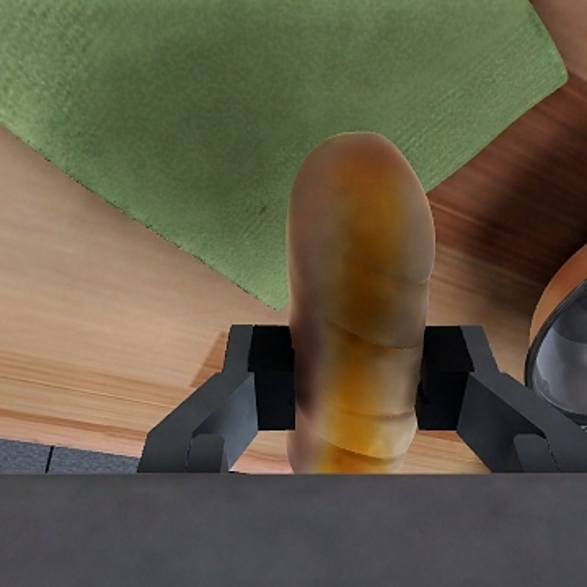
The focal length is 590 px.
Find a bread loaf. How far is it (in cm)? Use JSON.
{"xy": [341, 405], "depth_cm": 12.3}
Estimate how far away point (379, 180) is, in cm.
9.6
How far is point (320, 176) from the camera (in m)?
0.10
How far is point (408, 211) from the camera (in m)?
0.10
